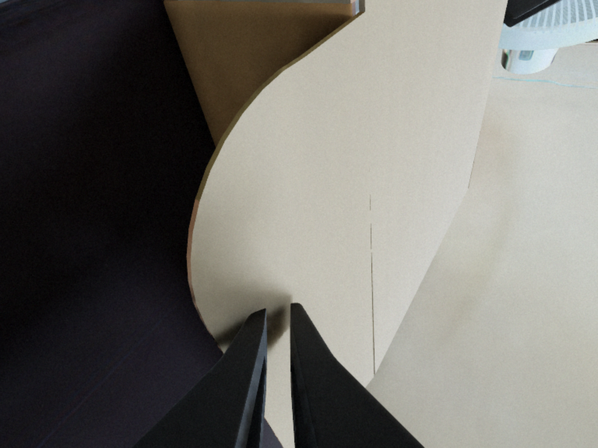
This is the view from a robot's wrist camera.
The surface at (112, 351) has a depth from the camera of 14.4 centimetres.
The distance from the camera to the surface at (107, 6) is 10.7 centimetres.
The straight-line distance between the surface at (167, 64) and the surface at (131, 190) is 4.8 centimetres.
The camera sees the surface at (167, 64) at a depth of 12.7 centimetres.
